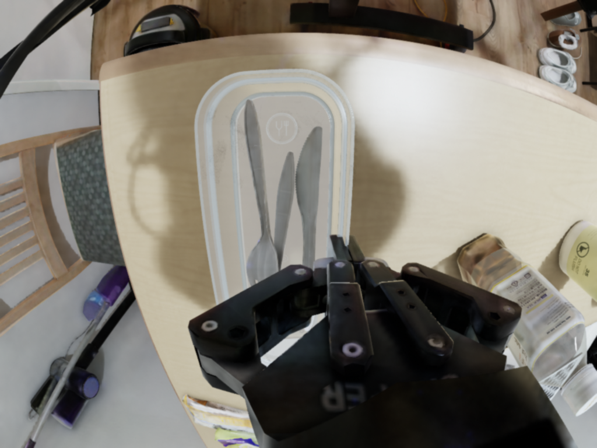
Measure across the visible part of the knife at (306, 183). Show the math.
Actual size: about 9.2 cm
Endpoints: (302, 263), (310, 132)
Size in the image = sqrt((310 - 302)^2 + (263 - 132)^2) = 131 px
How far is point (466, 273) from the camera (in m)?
0.26
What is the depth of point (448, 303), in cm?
10.3
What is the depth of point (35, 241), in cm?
58.0
